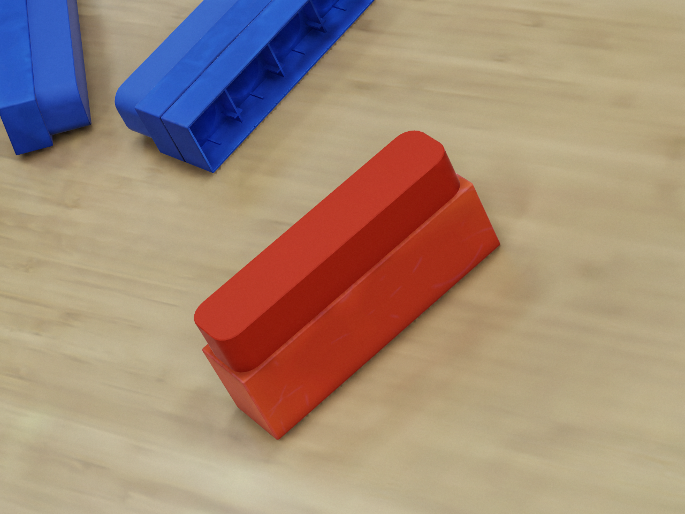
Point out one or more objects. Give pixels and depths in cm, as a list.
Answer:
- blue long building block (216,107): 105.7 cm
- red building block (295,325): 89.5 cm

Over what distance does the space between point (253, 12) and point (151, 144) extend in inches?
3.16

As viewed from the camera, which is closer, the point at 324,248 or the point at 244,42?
the point at 324,248

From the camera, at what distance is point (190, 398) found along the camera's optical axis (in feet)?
3.117

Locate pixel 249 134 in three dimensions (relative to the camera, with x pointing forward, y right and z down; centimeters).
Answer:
(105.2, -4.4, -5.7)

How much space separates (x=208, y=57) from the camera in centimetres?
105.2

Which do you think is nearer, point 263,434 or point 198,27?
point 263,434

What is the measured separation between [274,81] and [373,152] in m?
0.082

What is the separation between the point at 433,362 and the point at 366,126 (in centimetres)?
15.6

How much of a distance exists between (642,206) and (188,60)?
24.4 cm

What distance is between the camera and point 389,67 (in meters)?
1.050

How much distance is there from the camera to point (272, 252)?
0.903m

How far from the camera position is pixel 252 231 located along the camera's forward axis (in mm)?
1007

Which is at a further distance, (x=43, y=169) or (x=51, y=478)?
(x=43, y=169)

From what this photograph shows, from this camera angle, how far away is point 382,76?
104.7cm

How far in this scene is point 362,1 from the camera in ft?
3.570

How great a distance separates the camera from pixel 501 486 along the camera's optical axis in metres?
0.857

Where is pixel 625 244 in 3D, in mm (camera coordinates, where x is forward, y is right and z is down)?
(919, 116, -5)
